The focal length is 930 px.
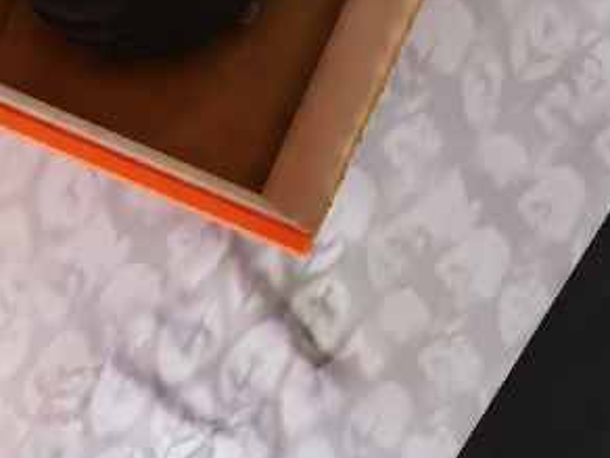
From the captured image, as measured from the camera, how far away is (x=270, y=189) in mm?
275

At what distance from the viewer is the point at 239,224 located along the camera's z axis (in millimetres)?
187

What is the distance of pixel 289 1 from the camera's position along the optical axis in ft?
0.937

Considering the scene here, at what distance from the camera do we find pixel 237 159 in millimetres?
289

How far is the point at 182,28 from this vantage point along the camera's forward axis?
10.10 inches

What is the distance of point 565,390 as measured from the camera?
424 mm

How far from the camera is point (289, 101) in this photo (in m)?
0.289

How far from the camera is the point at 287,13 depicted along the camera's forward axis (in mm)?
286

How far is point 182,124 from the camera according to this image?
285mm
